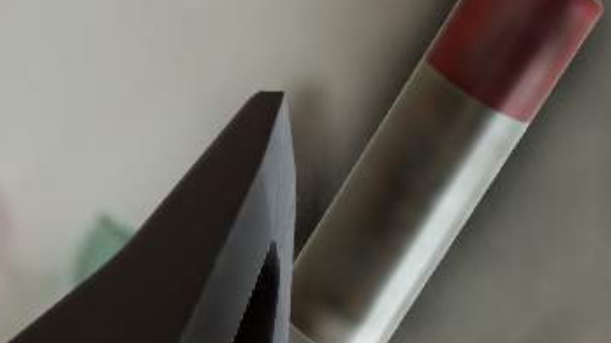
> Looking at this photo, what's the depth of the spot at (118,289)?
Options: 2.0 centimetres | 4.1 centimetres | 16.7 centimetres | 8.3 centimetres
8.3 centimetres
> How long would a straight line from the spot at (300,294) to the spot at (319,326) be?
0.4 centimetres
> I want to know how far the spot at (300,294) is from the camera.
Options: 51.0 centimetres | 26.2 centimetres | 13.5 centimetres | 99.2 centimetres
13.5 centimetres
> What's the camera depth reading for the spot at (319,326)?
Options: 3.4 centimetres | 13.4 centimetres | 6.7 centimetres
13.4 centimetres
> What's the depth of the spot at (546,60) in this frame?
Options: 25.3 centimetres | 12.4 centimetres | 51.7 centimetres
12.4 centimetres
